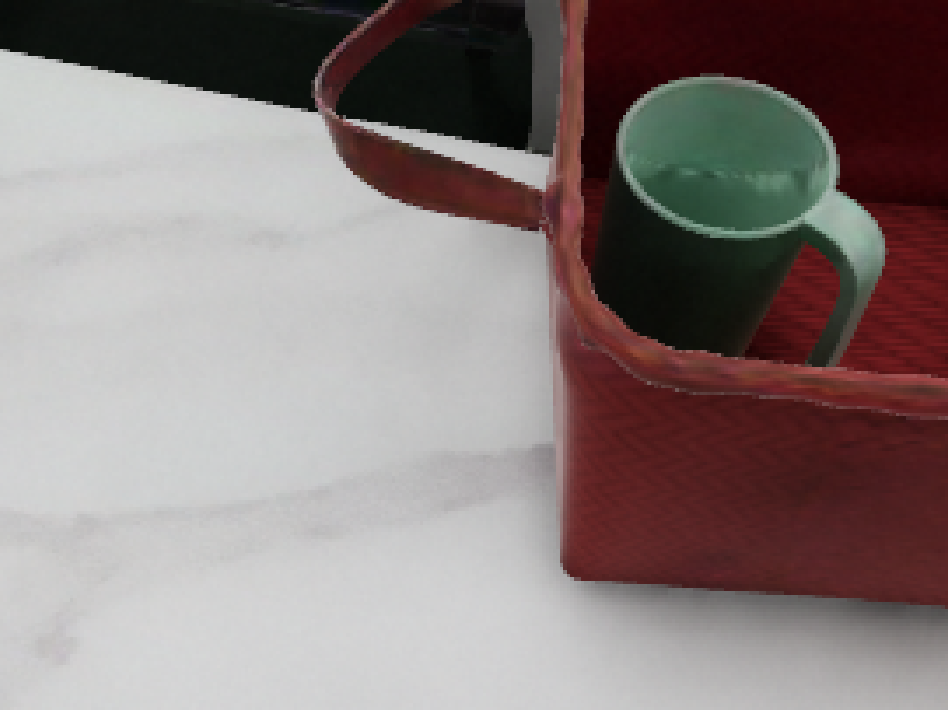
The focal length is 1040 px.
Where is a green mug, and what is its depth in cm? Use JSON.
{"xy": [687, 232], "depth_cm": 39.0}
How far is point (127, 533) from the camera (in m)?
0.46
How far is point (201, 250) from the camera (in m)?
0.54
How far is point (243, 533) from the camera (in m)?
0.46
